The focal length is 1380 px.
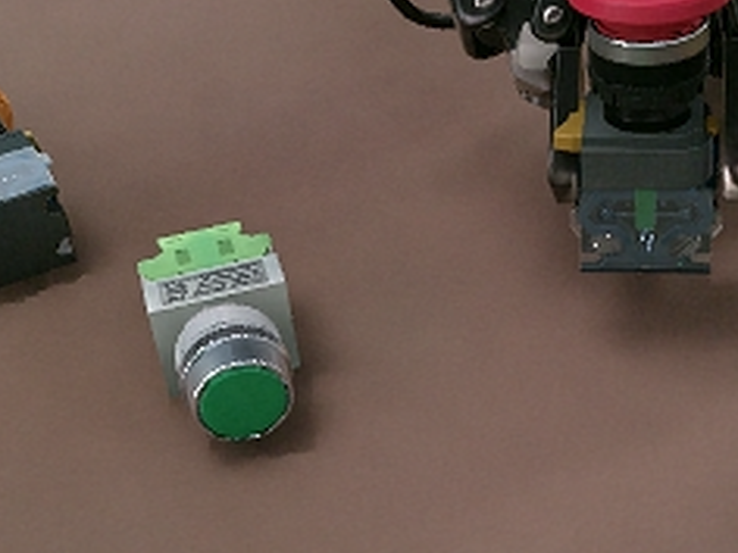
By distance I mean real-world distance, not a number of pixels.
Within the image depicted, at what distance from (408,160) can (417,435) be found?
0.135m

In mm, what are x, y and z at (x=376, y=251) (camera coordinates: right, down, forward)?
(2, -8, 421)

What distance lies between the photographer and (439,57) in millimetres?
520

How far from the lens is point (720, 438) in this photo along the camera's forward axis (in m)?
0.340

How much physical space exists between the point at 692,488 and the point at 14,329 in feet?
0.662

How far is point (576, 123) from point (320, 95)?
0.172m

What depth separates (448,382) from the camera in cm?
36.8

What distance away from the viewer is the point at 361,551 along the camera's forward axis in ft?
1.057

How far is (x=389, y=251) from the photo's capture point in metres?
0.421

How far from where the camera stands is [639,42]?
1.071 ft

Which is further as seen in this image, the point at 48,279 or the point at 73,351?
the point at 48,279

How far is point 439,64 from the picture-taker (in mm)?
516

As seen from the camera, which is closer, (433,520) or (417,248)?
(433,520)

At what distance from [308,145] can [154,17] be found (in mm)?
133

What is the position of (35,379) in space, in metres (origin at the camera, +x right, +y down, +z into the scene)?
(-0.093, 0.029, 0.388)

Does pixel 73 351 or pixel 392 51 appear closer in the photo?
pixel 73 351

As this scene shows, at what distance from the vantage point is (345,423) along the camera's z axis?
1.179 ft
